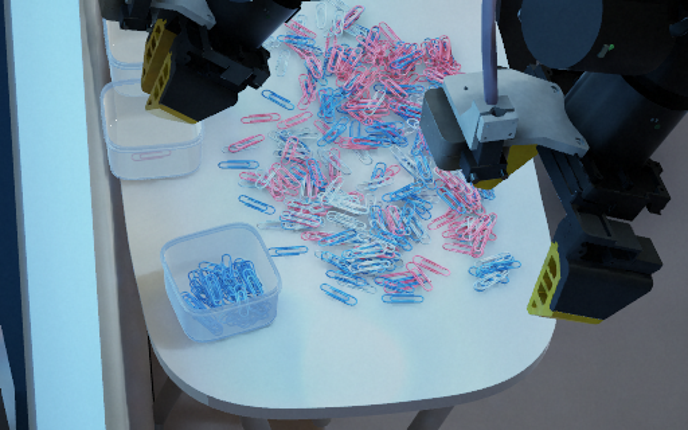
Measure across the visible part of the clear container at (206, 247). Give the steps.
Real size: about 8.1 cm
Edge pixels: (168, 296), (276, 266)
Size in pixels = sqrt((276 - 168)^2 + (296 - 266)^2) = 112 px
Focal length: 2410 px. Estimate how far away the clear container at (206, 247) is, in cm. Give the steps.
Depth = focal length * real size / size in pixels = 2410 * 8.1 / 112 = 174.3 cm
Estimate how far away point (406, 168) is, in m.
1.837
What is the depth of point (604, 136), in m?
1.290
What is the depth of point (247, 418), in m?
1.817
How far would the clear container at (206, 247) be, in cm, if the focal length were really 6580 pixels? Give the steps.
Depth = focal length * real size / size in pixels = 6580 * 8.1 / 112 = 475.9 cm
